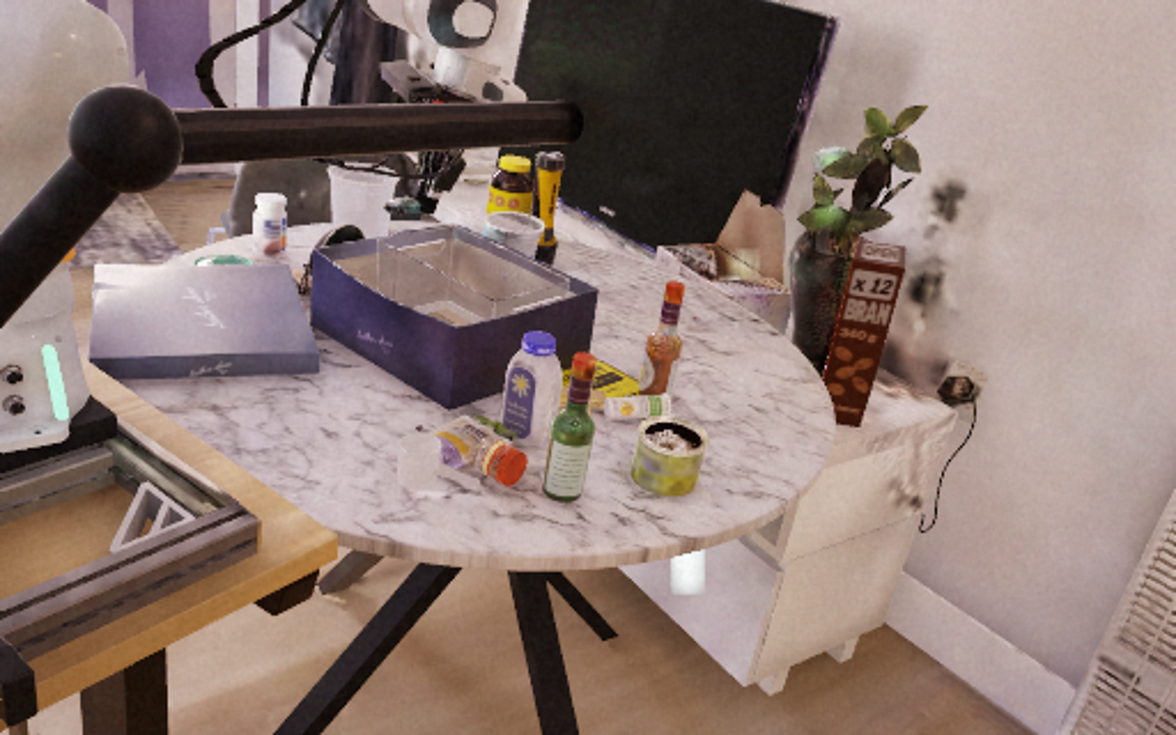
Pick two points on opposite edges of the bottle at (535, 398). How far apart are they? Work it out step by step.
Physical size: about 7.0 cm
Opposite edges: (503, 394), (559, 401)
Size in the image = sqrt((559 - 503)^2 + (401 - 394)^2) = 56 px
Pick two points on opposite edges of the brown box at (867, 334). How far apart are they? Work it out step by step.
Physical size: about 8.8 cm
Opposite edges: (836, 326), (886, 339)
Size in the image = sqrt((886 - 836)^2 + (339 - 326)^2) = 52 px
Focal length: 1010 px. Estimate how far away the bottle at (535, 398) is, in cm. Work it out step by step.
Depth = focal length * physical size / size in the image = 1010 * 7.0 / 56 = 126.2 cm
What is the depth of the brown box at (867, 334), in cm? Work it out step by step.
Depth = focal length * physical size / size in the image = 1010 * 8.8 / 52 = 170.9 cm
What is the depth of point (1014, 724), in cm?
203.5
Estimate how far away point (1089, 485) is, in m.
1.870
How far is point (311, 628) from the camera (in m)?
1.965
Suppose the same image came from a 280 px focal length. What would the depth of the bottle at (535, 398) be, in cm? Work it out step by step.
Depth = focal length * physical size / size in the image = 280 * 7.0 / 56 = 35.0 cm
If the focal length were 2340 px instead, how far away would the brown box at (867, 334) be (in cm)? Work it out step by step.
Depth = focal length * physical size / size in the image = 2340 * 8.8 / 52 = 396.0 cm
